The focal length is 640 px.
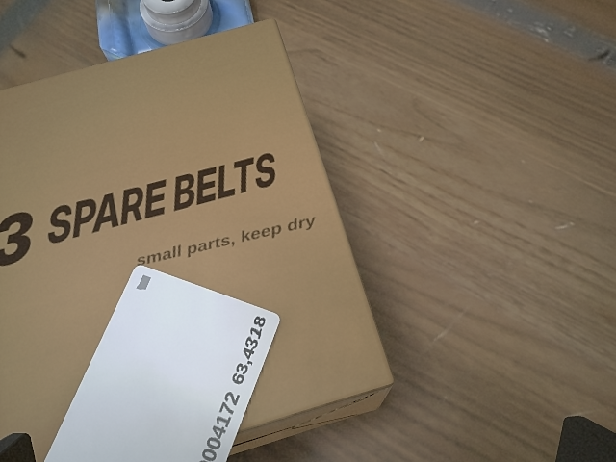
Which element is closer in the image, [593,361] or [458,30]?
[593,361]

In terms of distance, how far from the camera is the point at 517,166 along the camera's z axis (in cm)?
32.4

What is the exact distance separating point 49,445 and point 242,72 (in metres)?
0.148

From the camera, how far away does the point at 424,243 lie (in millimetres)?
312

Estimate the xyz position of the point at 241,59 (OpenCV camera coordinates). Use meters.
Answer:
(-0.026, -0.067, 0.248)

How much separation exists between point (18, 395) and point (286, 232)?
0.104 m

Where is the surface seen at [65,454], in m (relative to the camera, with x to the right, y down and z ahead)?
(-0.076, 0.071, 0.201)

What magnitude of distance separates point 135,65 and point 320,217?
0.316 ft

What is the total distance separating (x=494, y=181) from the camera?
0.322m

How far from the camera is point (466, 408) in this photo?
28.4cm

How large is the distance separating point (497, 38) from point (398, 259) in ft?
0.460

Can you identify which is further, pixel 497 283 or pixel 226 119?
pixel 497 283

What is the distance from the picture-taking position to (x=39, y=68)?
0.360 m

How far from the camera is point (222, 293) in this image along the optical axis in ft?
0.714

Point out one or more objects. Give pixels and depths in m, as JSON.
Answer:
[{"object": "white card", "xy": [170, 338], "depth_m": 0.211}]

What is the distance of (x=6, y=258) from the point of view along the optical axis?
8.86 inches

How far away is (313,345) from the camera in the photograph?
210mm

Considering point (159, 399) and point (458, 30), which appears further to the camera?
point (458, 30)
